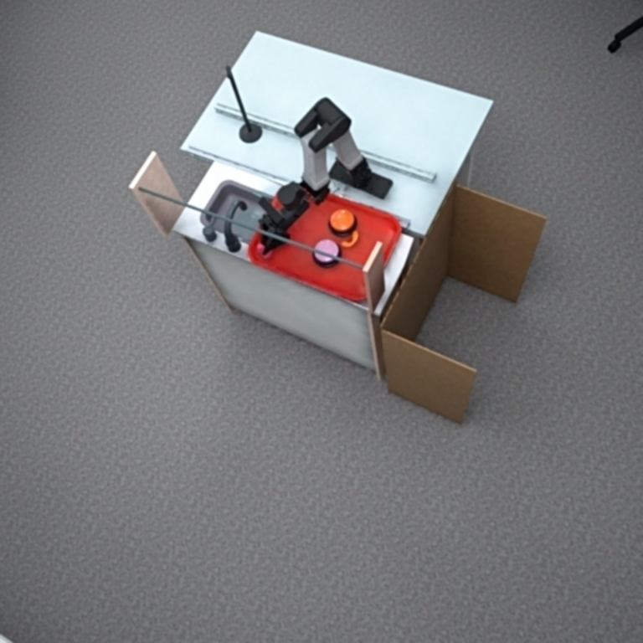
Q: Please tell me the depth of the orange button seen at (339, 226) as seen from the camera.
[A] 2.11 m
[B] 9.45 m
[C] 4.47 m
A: A
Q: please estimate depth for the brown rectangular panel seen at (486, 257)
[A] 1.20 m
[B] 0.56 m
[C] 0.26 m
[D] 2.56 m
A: D
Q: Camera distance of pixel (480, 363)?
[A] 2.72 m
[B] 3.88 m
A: A
